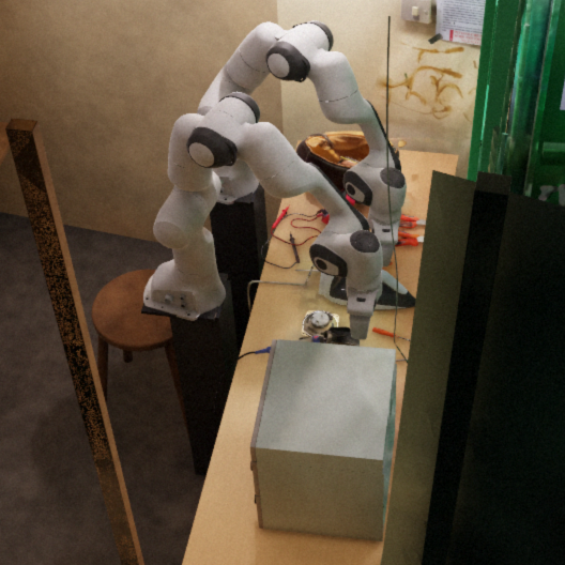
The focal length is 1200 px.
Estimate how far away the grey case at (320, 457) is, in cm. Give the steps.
Actual size ≈ 43.5 cm
Opposite edges: (312, 533), (332, 344)
Apparent size = √((332 − 312)² + (533 − 344)²) = 190 px
Distance from the camera = focal length × actual size / apparent size = 1200 × 43.5 / 190 = 274.7 cm
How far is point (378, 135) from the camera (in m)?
3.229
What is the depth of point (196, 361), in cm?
338.2
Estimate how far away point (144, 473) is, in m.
3.805
